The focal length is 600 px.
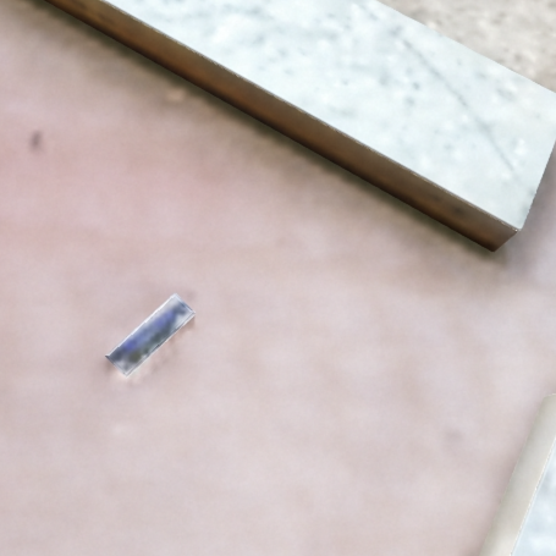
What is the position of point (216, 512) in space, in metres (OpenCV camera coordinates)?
(-0.013, 0.050, 0.127)

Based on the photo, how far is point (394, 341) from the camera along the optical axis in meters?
0.14

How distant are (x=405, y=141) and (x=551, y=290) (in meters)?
0.05

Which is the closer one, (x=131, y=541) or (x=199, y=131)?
(x=131, y=541)

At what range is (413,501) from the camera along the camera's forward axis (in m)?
0.13

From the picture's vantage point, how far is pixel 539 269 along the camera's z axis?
15.3cm

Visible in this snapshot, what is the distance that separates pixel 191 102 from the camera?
15.8 cm

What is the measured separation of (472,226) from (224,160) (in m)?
0.06

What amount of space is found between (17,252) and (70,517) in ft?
0.20

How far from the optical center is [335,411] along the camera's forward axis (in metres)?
0.14

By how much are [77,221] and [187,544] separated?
3.06 inches

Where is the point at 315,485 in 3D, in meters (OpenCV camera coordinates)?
(0.008, 0.045, 0.131)

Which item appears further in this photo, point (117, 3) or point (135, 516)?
point (117, 3)

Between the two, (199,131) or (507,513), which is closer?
(507,513)

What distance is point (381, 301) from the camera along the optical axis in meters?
0.15

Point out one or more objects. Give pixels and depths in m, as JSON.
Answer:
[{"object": "small rectangular chip", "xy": [161, 317], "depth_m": 0.136}]

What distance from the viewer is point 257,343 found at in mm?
139

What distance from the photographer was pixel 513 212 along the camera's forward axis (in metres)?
0.14
